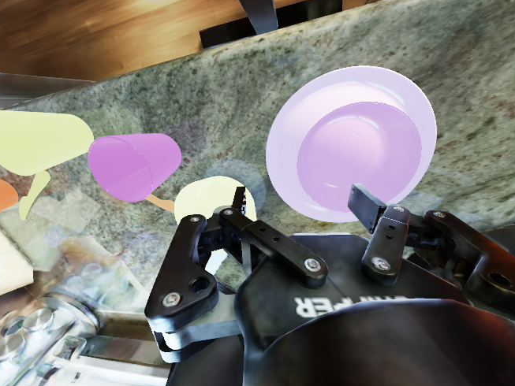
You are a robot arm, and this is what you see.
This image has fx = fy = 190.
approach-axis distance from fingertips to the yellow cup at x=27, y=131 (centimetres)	6.7
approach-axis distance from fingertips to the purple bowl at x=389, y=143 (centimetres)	6.8
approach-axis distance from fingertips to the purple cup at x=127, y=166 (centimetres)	9.2
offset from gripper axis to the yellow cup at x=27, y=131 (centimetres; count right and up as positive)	[-29.0, +4.0]
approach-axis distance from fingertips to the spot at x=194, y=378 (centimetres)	0.9
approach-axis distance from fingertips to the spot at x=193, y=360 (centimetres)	3.6
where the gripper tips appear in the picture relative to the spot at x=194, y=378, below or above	above
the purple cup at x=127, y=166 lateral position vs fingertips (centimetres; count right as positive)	-20.8
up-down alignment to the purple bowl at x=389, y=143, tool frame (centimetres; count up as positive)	+2.6
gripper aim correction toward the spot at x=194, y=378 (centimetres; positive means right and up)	[-14.3, -36.8]
